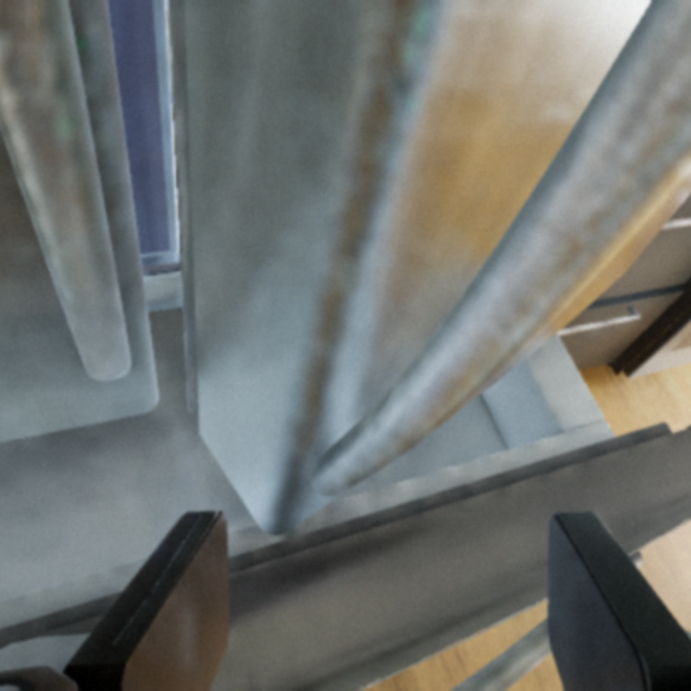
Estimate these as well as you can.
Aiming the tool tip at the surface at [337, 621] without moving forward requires 3.9 centimeters to the left and 21.6 centimeters down.
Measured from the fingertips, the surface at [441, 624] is 40.8 centimeters away.
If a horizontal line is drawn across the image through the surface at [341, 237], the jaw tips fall below it.
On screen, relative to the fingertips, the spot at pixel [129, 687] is lower.
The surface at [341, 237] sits 12.2 centimeters from the gripper's fingertips.
